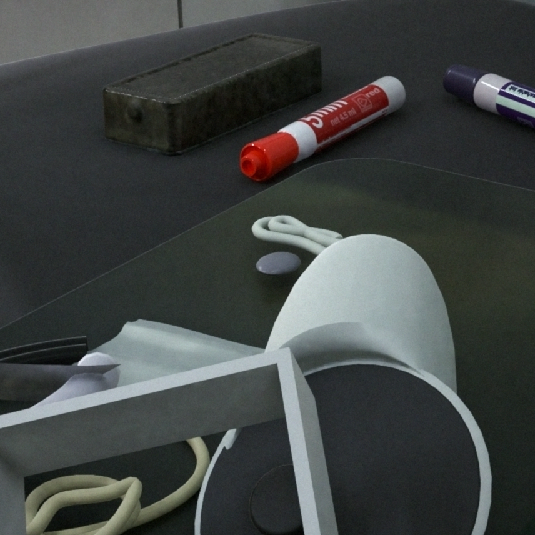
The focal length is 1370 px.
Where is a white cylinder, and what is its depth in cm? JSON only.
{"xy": [349, 498], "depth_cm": 23.2}
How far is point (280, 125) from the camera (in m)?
0.693
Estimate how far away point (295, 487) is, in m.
0.222
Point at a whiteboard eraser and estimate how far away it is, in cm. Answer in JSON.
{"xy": [222, 89], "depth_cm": 66.9}
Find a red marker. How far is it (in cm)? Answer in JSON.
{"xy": [387, 92], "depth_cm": 68.4}
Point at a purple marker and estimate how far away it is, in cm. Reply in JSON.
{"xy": [488, 94], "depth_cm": 68.1}
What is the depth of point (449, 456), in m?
0.227
